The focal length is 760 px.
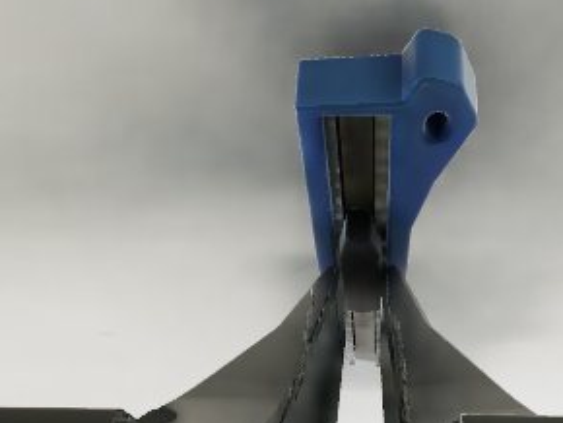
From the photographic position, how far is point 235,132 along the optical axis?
149 millimetres

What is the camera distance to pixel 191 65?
131mm

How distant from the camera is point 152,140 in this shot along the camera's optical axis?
154mm

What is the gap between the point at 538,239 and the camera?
0.586 ft

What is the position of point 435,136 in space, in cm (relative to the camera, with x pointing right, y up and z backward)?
(2.3, 1.1, -11.2)

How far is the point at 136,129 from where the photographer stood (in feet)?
0.494

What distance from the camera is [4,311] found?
0.838ft

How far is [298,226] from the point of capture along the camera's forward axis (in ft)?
0.599

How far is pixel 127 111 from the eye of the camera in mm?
145

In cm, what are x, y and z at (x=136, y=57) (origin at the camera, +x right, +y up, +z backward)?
(-2.4, 2.6, -13.1)

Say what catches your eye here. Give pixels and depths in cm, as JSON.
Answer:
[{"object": "blue utility knife", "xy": [367, 177], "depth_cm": 12.8}]

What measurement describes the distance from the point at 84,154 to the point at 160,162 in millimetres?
15
